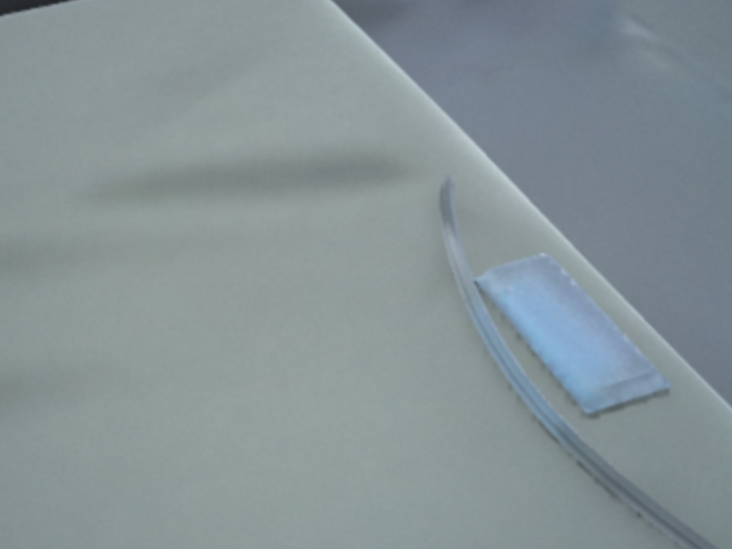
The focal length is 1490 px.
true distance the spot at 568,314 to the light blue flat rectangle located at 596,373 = 0.9 in
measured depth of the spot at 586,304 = 14.3 in
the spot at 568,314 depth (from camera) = 14.2 in
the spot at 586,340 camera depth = 13.9 in
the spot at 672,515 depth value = 12.0 in
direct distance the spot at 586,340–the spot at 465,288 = 1.5 in
